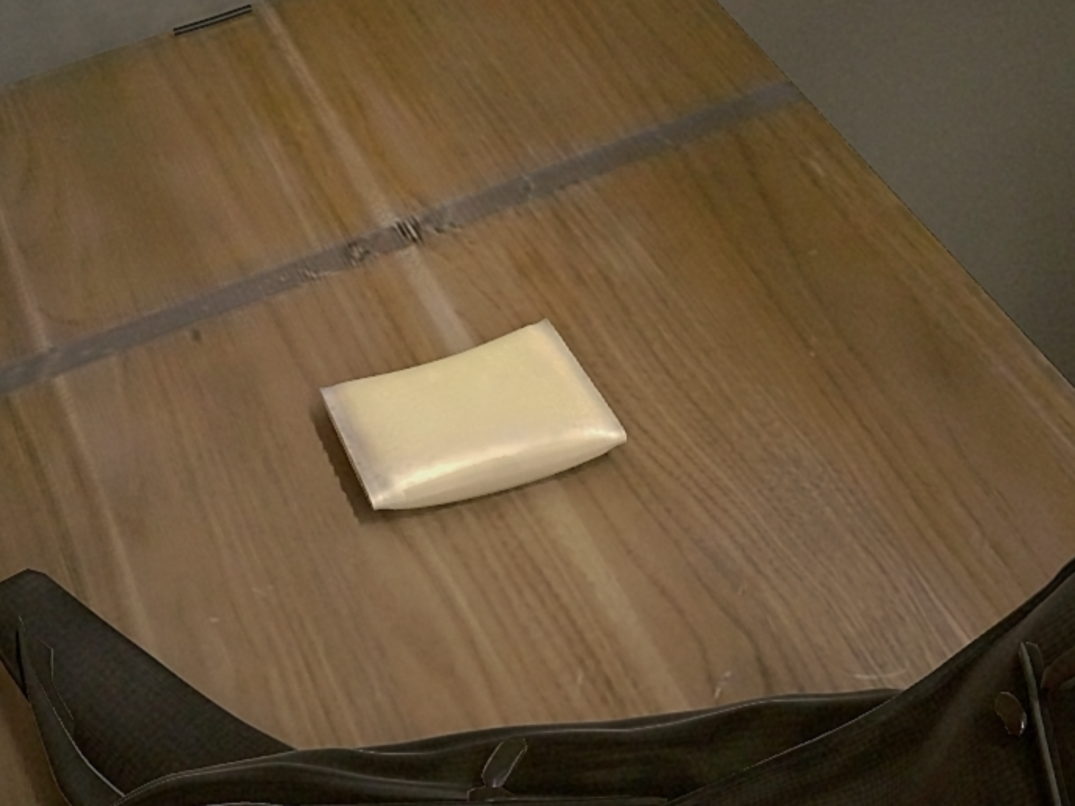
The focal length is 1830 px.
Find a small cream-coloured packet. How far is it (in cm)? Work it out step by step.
Location: (460, 424)
Opposite edges: (348, 458), (592, 383)
Apparent size = √((592 - 348)² + (458 - 383)²) = 255 px
Actual size ≈ 10.7 cm
Depth = focal length × actual size / apparent size = 1830 × 10.7 / 255 = 76.8 cm
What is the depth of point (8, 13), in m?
0.986
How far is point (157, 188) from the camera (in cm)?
93.2
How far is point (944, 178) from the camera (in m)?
1.348
